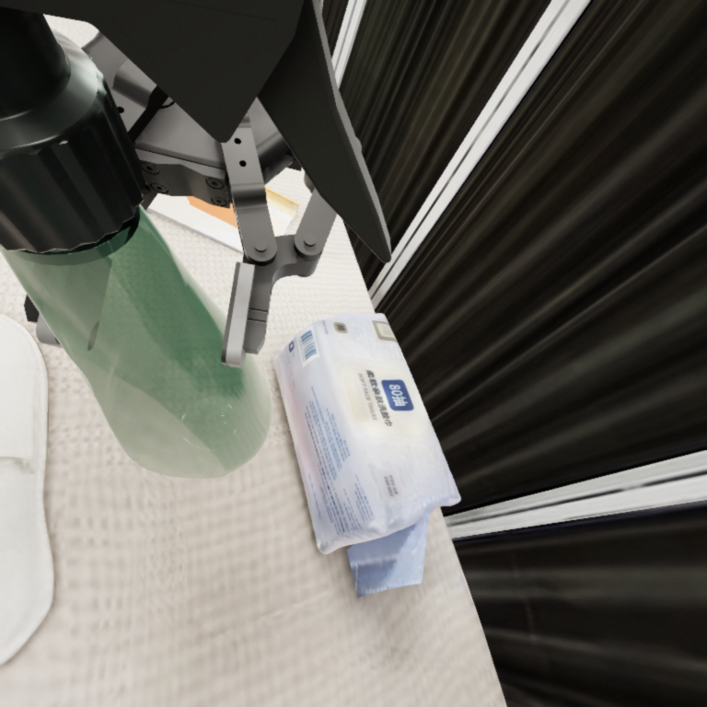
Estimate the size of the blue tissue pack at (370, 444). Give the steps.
Actual size ≈ 23.1 cm
Edge pixels: (339, 315), (404, 586)
Apparent size = √((404 - 339)² + (586 - 315)²) = 279 px
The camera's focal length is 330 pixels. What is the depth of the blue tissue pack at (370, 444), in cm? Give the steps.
Distance from the camera = focal length × actual size / apparent size = 330 × 23.1 / 279 = 27.3 cm
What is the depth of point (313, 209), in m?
0.13
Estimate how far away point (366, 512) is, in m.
0.24
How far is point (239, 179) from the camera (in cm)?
12.0
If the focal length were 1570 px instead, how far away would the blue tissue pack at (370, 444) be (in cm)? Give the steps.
Distance from the camera = focal length × actual size / apparent size = 1570 × 23.1 / 279 = 130.0 cm
